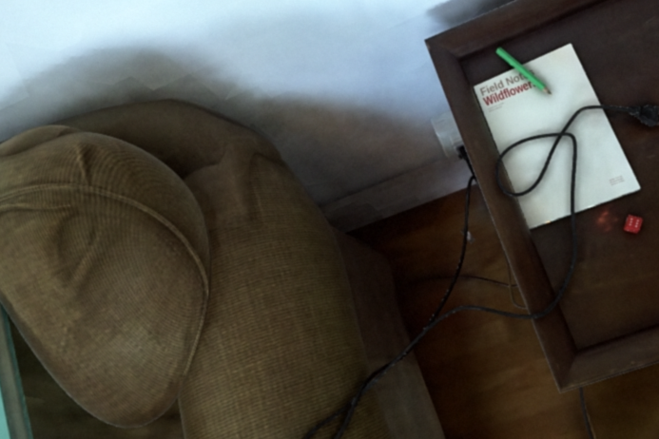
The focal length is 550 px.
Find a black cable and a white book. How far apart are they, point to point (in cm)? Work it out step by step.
Black cable: pixel (642, 112), depth ≈ 59.3 cm
White book: pixel (502, 105), depth ≈ 64.8 cm
Difference in the image plane ≈ 14.1 cm
Depth difference = 64.8 − 59.3 = 5.5 cm
Distance = √(difference in the image plane² + depth difference²) = √(14.1² + 5.5²) = 15.1 cm
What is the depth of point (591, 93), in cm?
62.5
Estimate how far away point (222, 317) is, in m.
0.610
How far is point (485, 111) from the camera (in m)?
0.652
